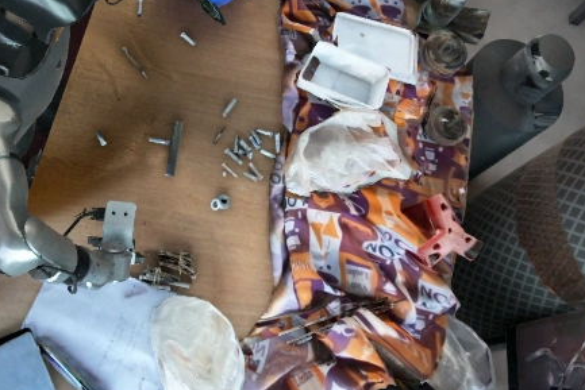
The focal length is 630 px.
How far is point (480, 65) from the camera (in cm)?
178.2
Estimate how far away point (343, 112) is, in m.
1.385
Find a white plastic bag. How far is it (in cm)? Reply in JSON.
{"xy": [184, 347], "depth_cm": 111.5}
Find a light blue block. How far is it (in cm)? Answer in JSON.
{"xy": [15, 355], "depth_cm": 106.2}
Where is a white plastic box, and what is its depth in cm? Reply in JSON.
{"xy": [350, 82], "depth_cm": 147.4}
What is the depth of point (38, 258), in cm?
81.9
